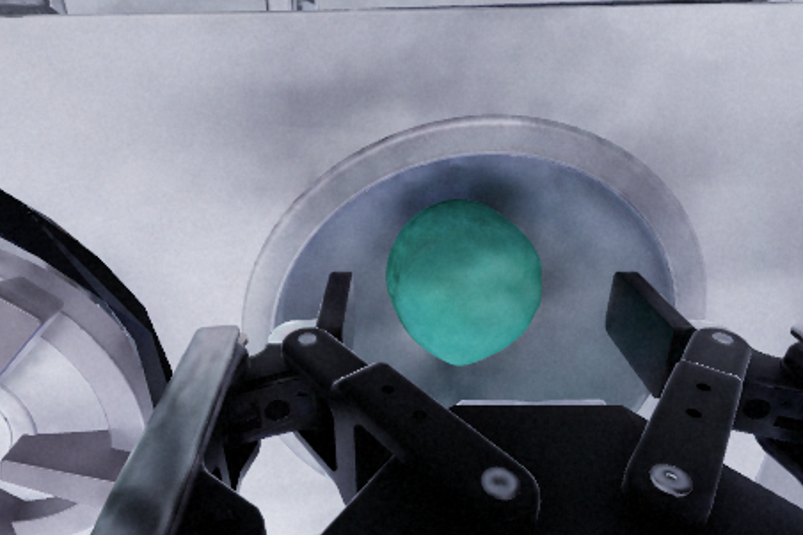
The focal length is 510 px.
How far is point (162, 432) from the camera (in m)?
0.083
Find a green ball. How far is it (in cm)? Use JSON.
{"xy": [439, 285], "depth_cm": 17.5}
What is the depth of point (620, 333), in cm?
15.5
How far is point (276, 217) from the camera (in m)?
0.157
